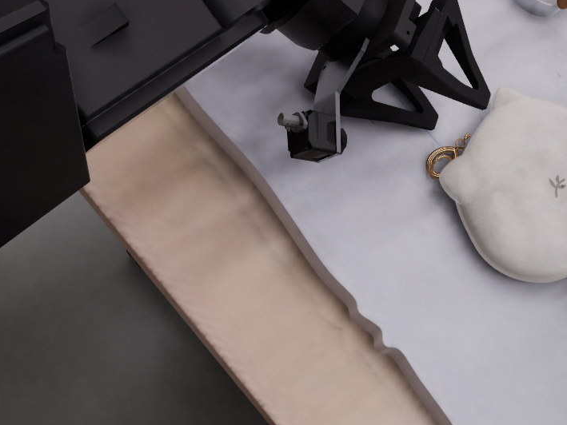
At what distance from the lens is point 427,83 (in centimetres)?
44.6

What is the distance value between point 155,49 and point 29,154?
8.7 cm

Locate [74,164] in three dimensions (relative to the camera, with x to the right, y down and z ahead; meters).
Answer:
(-0.092, -0.021, 0.323)

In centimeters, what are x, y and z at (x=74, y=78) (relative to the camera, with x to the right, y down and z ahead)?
(-9.1, -5.9, 32.1)

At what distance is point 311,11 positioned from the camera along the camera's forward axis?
42.9 cm

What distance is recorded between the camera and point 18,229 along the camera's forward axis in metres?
0.312

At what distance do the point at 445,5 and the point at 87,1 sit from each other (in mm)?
227

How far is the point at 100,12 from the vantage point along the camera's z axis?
0.338 meters

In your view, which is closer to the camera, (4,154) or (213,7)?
(4,154)

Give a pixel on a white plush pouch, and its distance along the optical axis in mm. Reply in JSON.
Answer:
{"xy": [536, 168], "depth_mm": 503}

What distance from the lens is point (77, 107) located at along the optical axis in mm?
319

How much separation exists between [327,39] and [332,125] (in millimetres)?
56

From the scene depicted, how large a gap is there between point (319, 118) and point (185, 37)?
9.9 centimetres

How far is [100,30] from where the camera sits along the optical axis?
32.9cm

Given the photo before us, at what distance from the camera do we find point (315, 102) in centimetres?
45.5

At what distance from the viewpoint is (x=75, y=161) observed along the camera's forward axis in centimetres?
32.3
